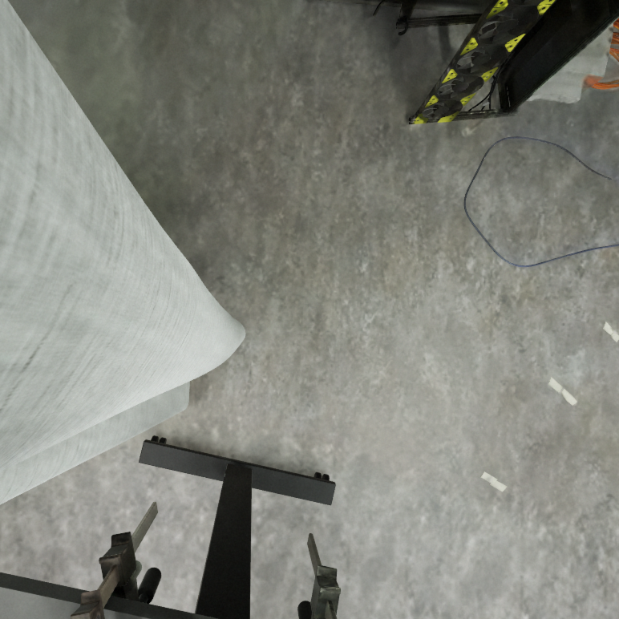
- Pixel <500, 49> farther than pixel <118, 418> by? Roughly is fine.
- 0.7 meters behind.
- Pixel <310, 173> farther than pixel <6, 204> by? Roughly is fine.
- 1.4 meters behind.
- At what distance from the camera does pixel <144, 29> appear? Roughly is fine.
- Looks like 1.4 meters.
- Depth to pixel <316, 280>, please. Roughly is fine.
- Its depth is about 1.4 meters.
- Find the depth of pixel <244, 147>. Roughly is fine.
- 1.4 meters.
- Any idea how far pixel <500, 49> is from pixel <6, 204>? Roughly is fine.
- Close to 1.4 meters.
